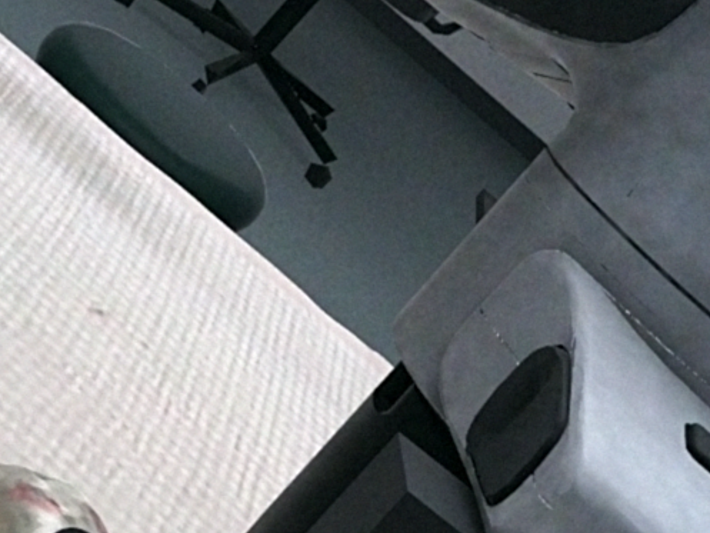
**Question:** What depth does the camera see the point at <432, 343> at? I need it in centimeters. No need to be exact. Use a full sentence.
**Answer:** The photo places the point at <432, 343> at a depth of 35 cm.

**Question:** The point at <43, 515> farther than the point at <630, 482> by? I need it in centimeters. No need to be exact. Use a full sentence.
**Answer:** The additional distance from the camera to the point at <43, 515>, beyond the point at <630, 482>, is 36 cm.

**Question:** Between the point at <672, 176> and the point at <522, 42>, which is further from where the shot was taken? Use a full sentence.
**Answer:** Checking the point at <522, 42> against the point at <672, 176>, the farther from the camera turns out to be the point at <522, 42>.

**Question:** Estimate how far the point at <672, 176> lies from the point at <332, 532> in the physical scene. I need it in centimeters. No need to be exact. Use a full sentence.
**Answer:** The point at <332, 532> and the point at <672, 176> sit about 9 cm from each other.

